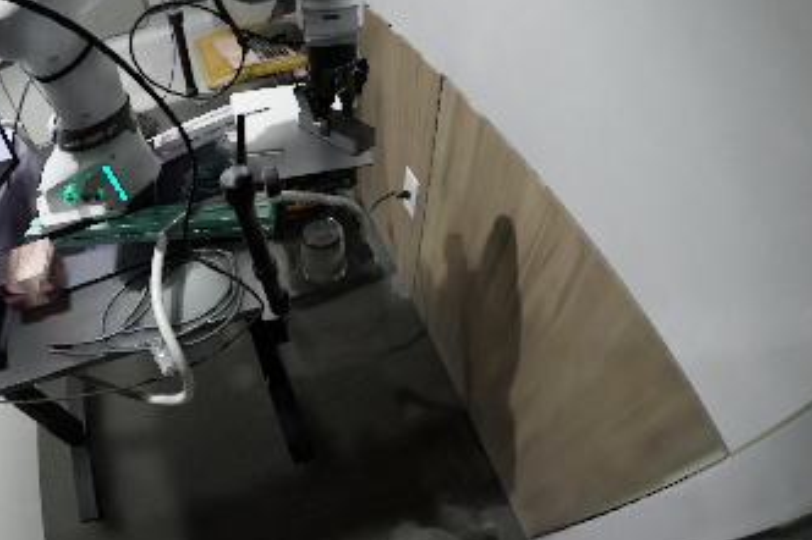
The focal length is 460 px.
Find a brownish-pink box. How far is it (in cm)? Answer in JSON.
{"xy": [25, 274], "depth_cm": 52.2}
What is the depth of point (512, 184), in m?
0.840
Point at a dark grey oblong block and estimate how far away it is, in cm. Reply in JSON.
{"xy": [363, 135], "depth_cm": 66.0}
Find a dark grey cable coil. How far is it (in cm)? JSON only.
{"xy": [167, 365], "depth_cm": 50.3}
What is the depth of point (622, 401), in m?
0.669
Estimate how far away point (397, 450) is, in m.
1.349
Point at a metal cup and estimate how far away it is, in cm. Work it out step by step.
Location: (328, 243)
Opposite edges: (324, 218), (324, 282)
Apparent span = 282 - 218 = 64 px
Actual span ≈ 8.6 cm
Depth = focal length * actual span / apparent span = 460 * 8.6 / 64 = 61.8 cm
